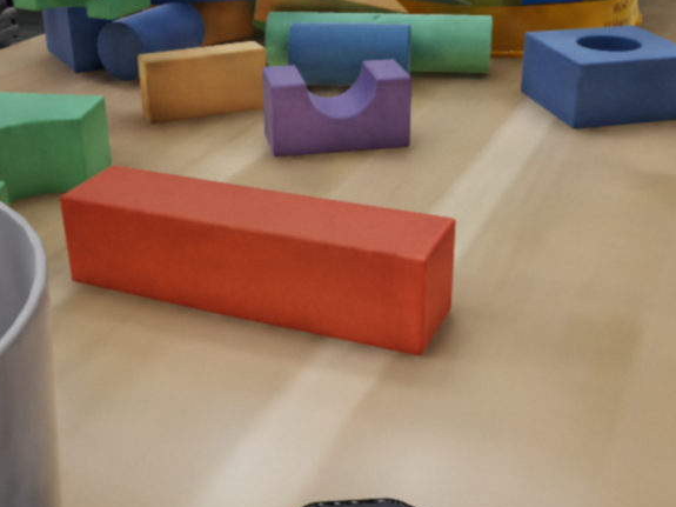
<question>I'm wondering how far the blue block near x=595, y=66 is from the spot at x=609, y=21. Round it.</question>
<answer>0.19m</answer>
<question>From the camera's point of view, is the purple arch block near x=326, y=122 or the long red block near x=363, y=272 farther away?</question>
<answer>the purple arch block</answer>
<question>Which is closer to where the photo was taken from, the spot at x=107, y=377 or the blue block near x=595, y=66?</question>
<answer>the spot at x=107, y=377</answer>
